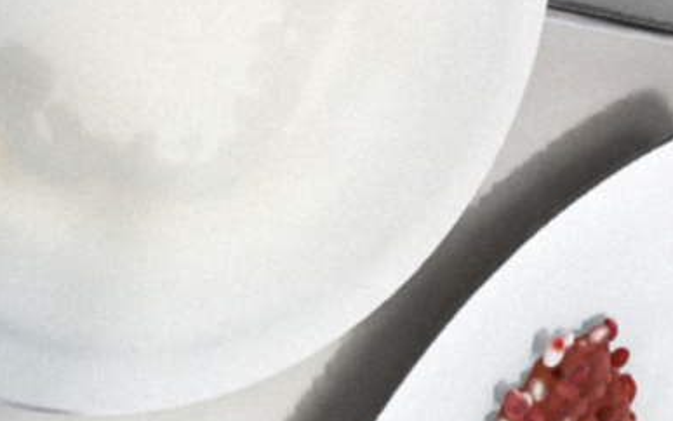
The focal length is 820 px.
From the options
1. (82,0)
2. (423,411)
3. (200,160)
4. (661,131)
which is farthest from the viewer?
(661,131)

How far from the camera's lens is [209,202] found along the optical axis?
167 millimetres

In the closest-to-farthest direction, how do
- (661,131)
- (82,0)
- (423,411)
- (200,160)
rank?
(82,0) < (200,160) < (423,411) < (661,131)

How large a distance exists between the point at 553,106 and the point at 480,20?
0.064 meters

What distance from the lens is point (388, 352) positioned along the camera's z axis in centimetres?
22.6

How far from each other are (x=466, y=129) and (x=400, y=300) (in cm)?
6.1

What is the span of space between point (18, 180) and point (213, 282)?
4.2 cm

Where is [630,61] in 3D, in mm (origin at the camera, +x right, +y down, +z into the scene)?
(86, -44, 240)

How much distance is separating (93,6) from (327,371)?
0.115 m

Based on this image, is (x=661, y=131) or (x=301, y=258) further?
(x=661, y=131)

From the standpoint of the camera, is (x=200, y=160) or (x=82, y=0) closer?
(x=82, y=0)

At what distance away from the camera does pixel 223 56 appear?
157 millimetres

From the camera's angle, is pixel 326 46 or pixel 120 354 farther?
pixel 326 46

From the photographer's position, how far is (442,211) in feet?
0.585

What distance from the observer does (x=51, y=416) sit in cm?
17.1

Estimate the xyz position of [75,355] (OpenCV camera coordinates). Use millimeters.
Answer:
(-44, 25, 141)

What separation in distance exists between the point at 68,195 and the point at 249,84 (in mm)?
41

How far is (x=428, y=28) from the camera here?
0.568 ft

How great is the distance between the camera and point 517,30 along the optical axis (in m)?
0.172

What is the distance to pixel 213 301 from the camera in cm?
16.2

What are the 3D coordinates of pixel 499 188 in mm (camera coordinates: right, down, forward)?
(45, -6, 227)

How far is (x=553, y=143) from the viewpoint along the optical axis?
234 mm

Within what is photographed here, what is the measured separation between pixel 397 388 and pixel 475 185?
56mm
